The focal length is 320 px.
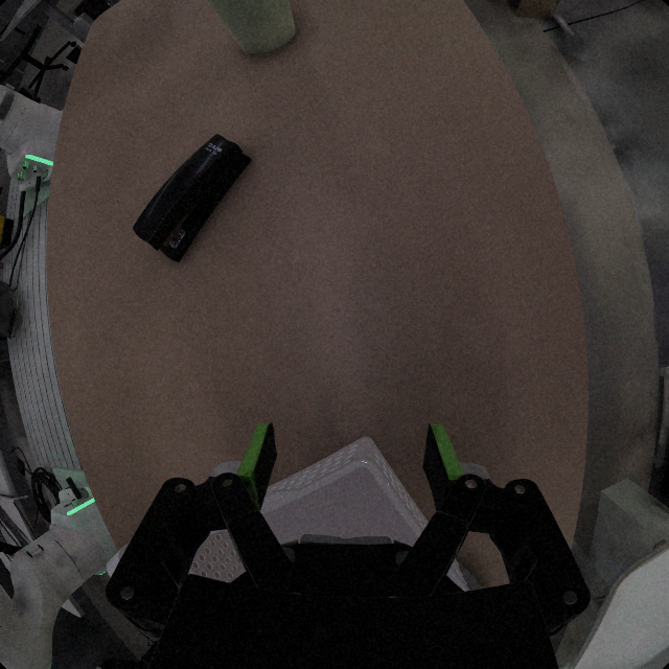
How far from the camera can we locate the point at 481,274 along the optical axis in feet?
0.803

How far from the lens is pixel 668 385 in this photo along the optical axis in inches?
35.60

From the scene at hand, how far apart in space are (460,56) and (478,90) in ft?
0.163

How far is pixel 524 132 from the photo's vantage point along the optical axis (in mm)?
228

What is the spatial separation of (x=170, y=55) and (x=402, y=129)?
0.327 m

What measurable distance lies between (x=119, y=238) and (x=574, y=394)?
486mm

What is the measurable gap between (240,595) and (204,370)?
271 mm

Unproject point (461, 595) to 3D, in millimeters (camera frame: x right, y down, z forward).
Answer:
(18, 37, 32)

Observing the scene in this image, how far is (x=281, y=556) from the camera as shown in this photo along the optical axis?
0.074 metres

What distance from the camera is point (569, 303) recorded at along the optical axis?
235 millimetres

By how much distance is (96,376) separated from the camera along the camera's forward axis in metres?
0.302

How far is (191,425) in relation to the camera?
287 millimetres

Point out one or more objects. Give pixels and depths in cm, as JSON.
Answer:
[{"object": "black stapler", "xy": [161, 230], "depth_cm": 22.9}]

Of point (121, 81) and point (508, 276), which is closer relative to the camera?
point (508, 276)

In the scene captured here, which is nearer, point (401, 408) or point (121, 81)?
point (401, 408)

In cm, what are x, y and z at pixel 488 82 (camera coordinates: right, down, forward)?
(15.5, -25.3, 22.8)

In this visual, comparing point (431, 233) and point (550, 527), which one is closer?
point (550, 527)

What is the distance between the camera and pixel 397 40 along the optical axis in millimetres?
236
